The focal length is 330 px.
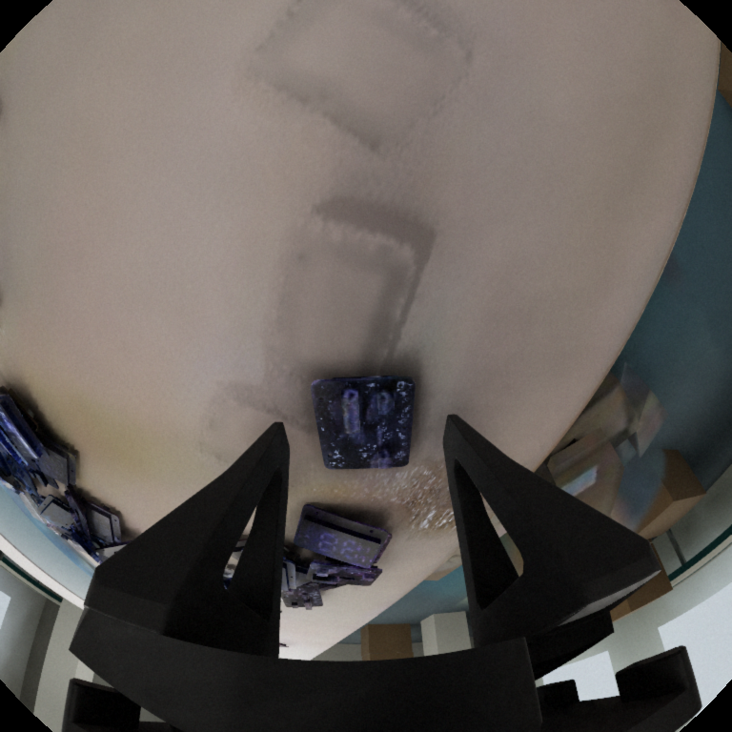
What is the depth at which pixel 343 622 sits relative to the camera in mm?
321

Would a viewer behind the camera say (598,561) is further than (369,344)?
No

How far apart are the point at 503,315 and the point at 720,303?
1722 millimetres

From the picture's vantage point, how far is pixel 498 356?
105 mm

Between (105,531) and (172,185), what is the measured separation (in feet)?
0.789

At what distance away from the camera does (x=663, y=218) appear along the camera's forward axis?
0.241ft

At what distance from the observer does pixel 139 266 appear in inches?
3.25

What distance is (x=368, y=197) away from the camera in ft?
0.251

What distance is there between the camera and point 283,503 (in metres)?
0.098

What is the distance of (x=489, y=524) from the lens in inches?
3.47

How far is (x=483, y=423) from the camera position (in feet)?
0.401

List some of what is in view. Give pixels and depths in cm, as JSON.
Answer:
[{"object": "display board", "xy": [378, 415], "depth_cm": 11.0}]

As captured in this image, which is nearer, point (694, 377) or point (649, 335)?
point (649, 335)

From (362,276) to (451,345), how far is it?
0.036 meters

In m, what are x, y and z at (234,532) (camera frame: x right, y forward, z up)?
(-0.028, 0.060, -0.035)

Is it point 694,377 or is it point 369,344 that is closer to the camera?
point 369,344

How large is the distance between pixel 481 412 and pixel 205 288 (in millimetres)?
104

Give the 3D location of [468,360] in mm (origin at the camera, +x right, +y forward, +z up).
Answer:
(34, 105, 2)
